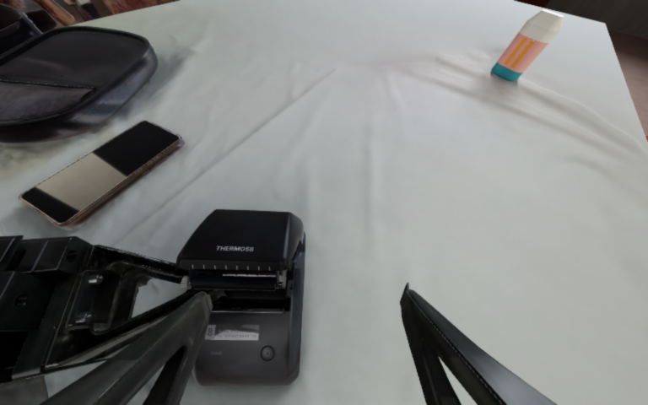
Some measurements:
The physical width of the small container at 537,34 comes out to 6 cm.
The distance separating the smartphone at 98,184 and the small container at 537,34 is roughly 81 cm.
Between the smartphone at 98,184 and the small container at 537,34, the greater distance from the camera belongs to the small container.
